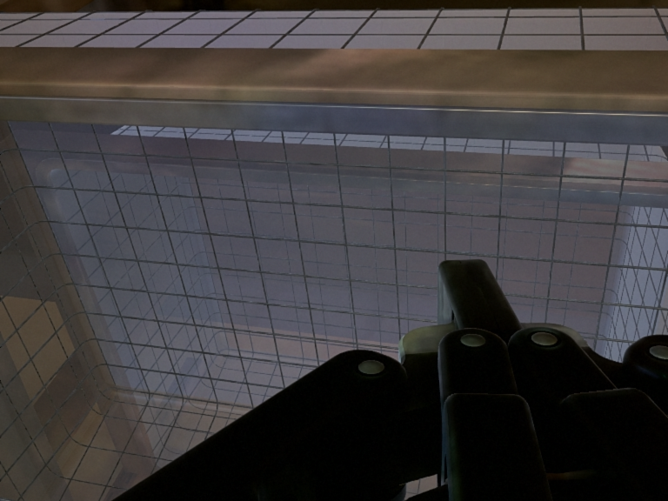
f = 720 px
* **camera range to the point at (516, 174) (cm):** 43.5
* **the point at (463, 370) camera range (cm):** 11.6
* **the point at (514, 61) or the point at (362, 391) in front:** point at (362, 391)
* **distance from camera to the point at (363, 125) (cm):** 23.4
